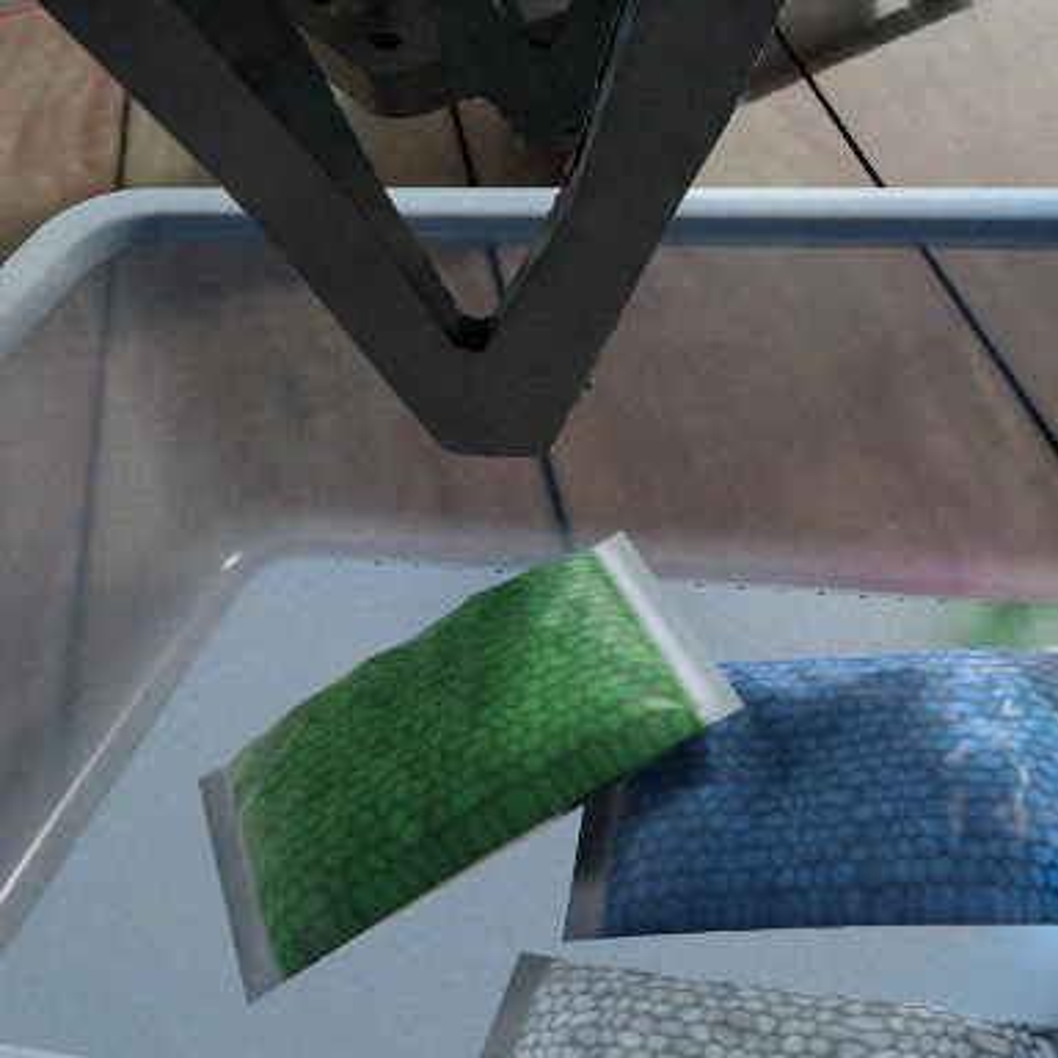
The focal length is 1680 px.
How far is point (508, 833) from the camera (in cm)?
20.7
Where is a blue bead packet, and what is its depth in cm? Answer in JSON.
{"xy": [916, 753], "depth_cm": 21.0}
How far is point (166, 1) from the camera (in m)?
0.126
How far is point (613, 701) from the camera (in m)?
0.209
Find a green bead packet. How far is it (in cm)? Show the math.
Position in the image: (287, 827)
Edges: (220, 885), (677, 611)
Apparent size = √((677 − 220)² + (885 − 611)²) = 533 px
Physical size ≈ 7.0 cm
Depth = focal length × physical size / apparent size = 1680 × 7.0 / 533 = 22.1 cm
